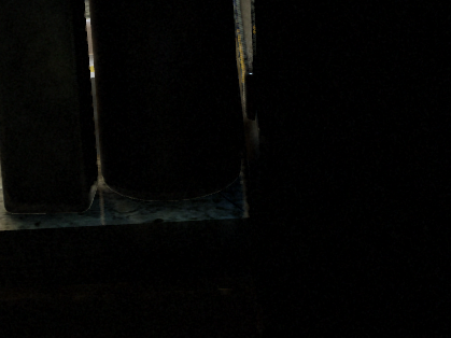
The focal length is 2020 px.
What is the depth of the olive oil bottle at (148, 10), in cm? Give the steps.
True size ≈ 8.8 cm
Edges: (89, 14), (233, 6)
Size in pixels = √((233 − 89)² + (14 − 6)²) = 144 px
Depth = focal length × true size ÷ size in pixels = 2020 × 8.8 ÷ 144 = 123.4 cm
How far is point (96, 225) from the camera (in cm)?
121.2
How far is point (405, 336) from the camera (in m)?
1.263
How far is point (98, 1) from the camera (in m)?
1.219
